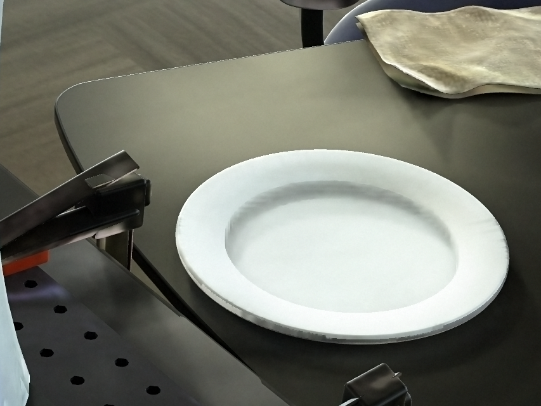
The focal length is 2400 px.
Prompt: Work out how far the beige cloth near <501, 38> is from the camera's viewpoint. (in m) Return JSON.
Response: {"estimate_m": 1.62}

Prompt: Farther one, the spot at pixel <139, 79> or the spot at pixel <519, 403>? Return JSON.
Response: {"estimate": "spot at pixel <139, 79>"}

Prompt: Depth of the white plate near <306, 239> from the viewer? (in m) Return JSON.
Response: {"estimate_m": 1.40}

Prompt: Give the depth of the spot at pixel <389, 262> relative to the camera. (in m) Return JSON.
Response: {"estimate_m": 1.39}

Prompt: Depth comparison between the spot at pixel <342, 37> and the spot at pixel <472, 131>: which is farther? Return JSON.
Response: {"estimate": "spot at pixel <342, 37>"}

